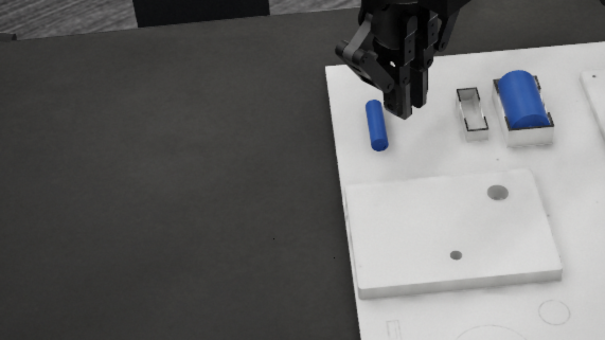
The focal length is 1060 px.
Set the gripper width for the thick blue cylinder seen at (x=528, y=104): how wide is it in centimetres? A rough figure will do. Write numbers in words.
Three centimetres
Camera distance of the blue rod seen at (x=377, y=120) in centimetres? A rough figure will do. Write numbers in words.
Ninety centimetres
